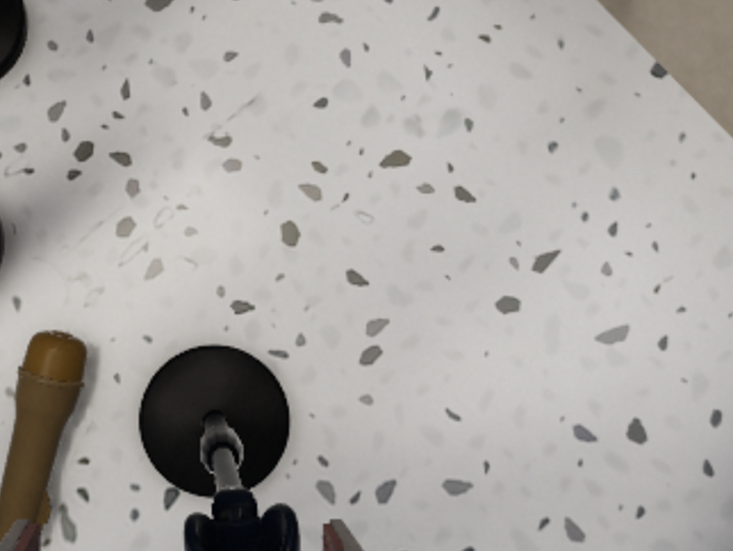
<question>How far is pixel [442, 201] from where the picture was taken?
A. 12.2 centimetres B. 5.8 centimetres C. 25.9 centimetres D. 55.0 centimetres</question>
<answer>D</answer>
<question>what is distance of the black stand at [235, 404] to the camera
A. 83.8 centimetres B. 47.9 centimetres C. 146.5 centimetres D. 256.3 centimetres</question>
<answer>B</answer>
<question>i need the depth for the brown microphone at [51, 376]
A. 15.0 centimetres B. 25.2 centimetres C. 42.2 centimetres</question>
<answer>C</answer>
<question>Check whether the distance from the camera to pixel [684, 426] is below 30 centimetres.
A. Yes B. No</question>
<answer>B</answer>
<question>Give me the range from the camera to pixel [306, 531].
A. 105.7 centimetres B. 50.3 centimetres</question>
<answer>B</answer>
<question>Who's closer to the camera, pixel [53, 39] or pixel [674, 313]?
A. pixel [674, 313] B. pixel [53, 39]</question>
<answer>B</answer>
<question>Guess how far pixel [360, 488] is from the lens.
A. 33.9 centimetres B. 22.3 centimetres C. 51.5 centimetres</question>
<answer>C</answer>
